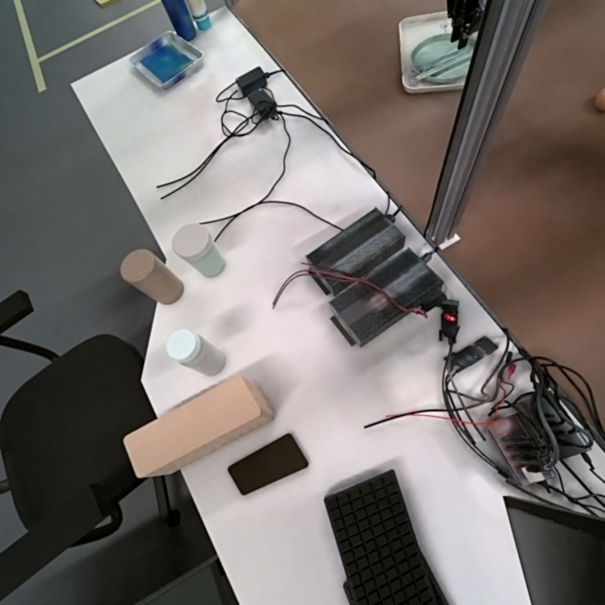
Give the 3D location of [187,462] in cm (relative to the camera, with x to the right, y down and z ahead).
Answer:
(-20.8, 28.9, 62.1)

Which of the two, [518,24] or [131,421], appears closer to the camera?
[518,24]

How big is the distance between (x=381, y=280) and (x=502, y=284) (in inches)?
9.33

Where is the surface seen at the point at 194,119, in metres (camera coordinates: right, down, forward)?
(-0.324, -0.550, 1.031)

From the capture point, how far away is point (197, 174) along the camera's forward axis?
0.93 metres

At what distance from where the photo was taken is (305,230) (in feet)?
2.64

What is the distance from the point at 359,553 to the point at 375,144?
0.86 m

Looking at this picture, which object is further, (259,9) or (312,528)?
(259,9)

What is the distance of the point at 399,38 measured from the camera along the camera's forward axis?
100.7cm

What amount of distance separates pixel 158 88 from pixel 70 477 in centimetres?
120.2

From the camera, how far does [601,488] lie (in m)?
0.52

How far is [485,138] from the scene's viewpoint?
1.619ft

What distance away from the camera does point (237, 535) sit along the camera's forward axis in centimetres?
58.5

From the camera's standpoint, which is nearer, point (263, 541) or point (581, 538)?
point (581, 538)

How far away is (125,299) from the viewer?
171.7cm

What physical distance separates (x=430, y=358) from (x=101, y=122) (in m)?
1.22

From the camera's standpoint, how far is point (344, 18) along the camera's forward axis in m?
1.09
